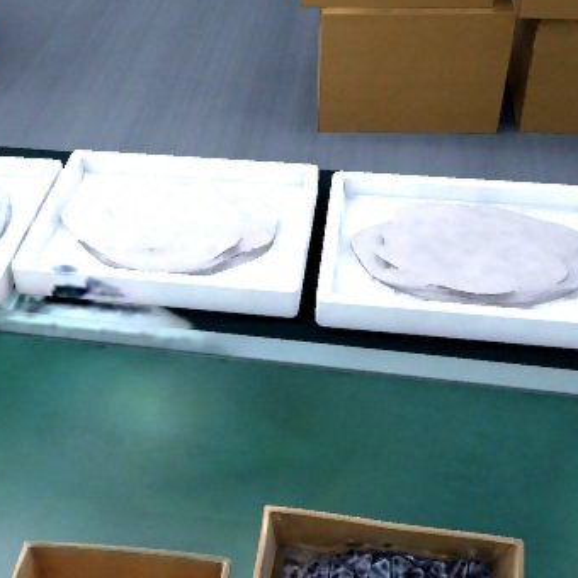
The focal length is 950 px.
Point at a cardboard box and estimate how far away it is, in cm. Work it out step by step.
Location: (340, 529)
Edge pixels: (260, 541), (523, 541)
Span in the image = 523 - 260 = 263 px
Physical span ≈ 21.9 cm
Depth = focal length × physical span / span in the image = 950 × 21.9 / 263 = 79.1 cm
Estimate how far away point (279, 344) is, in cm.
118.8
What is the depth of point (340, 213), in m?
1.352
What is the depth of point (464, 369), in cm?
113.8
